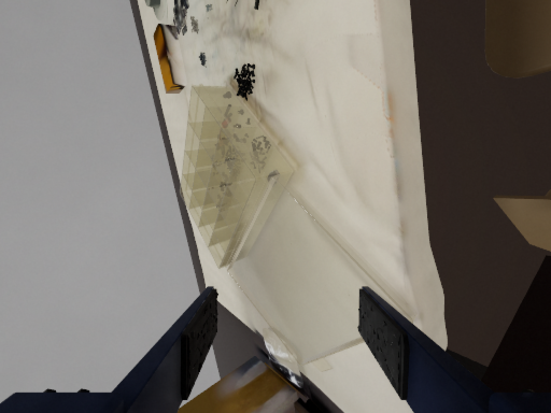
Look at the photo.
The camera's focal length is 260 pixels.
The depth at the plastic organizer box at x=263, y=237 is 35.9 cm.
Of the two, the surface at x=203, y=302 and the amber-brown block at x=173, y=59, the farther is the amber-brown block at x=173, y=59.
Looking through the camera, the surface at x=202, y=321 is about 11.6 cm away.
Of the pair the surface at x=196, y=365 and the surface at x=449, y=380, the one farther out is the surface at x=196, y=365.
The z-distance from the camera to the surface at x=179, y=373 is 9.4 cm.
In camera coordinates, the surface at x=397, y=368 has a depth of 9.8 cm.
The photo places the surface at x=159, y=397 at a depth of 7.8 cm.
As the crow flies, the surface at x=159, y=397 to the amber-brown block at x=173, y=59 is 55.1 cm.
